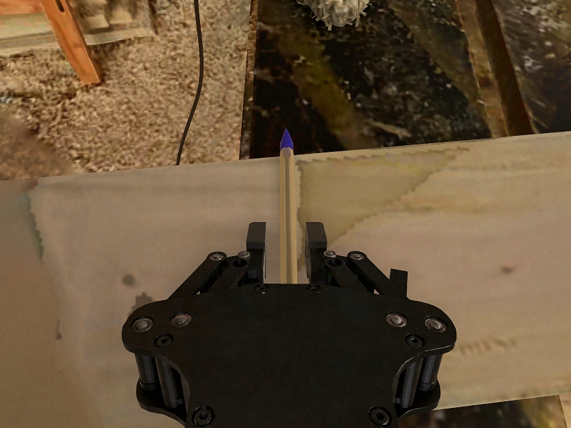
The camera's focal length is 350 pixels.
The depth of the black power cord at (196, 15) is 25.7 inches.
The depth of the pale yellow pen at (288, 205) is 6.9 inches.
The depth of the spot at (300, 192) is 7.3 inches.
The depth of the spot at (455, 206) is 7.2 inches.
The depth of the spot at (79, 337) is 6.1 inches.
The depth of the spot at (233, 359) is 3.4 inches.
